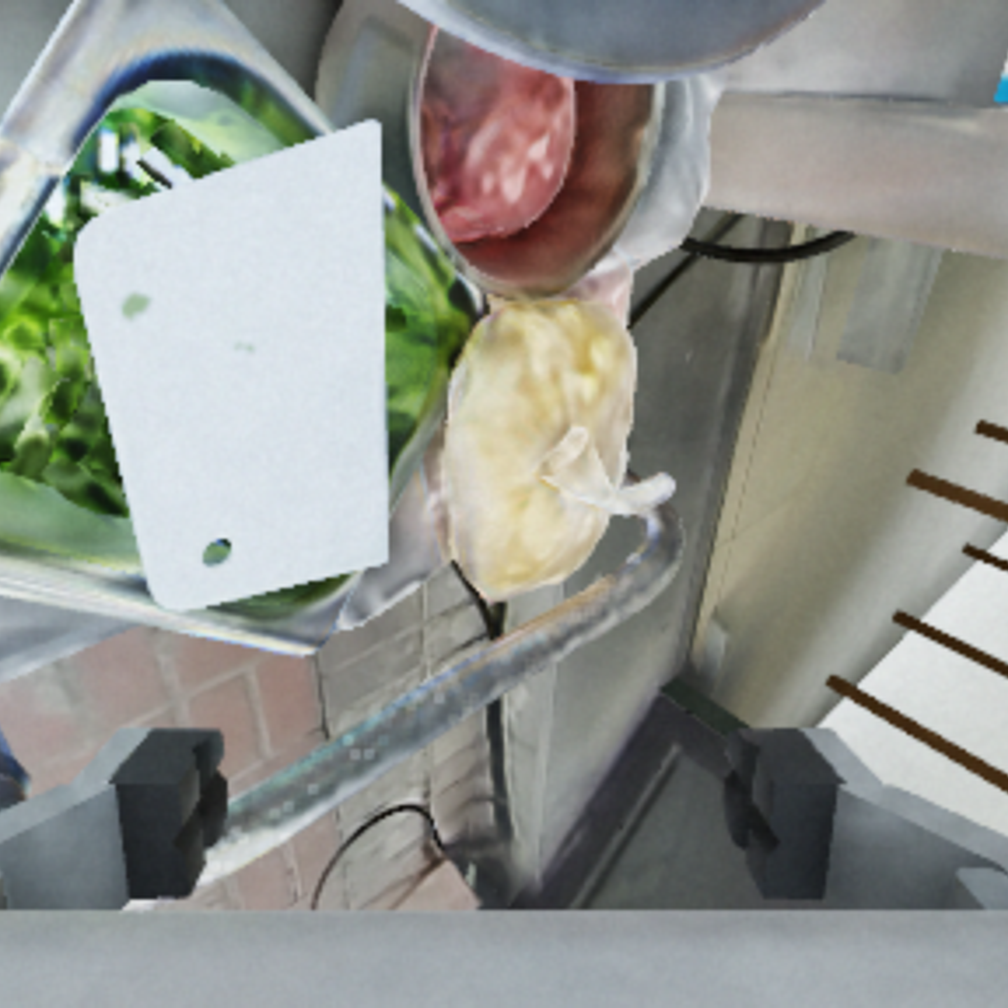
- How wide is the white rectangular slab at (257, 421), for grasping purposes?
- Somewhere near 0.087 metres.
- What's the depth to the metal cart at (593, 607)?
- It's about 0.319 metres away.
